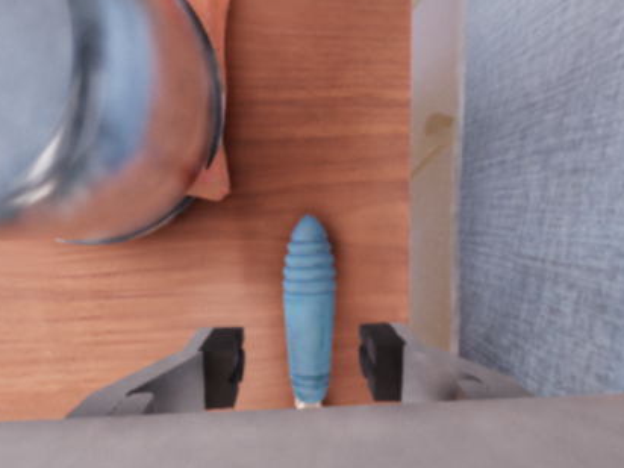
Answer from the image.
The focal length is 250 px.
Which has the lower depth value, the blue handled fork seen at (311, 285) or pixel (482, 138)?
blue handled fork seen at (311, 285)
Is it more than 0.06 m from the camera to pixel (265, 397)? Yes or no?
Yes.
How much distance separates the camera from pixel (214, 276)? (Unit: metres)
0.114
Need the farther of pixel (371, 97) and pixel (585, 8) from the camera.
pixel (585, 8)
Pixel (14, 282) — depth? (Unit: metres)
0.106
